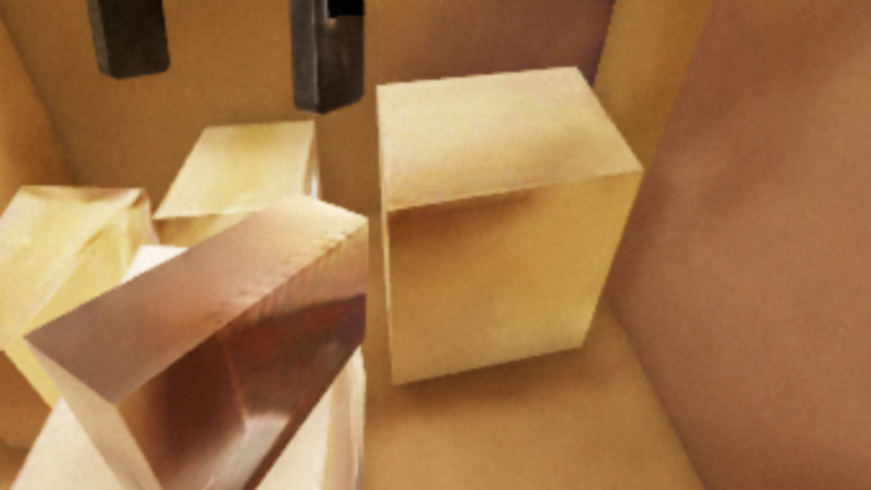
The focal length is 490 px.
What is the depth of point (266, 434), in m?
0.21
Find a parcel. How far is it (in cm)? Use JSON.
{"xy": [173, 341], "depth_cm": 15.1}
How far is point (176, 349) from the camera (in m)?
0.15
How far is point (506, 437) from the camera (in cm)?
37.6
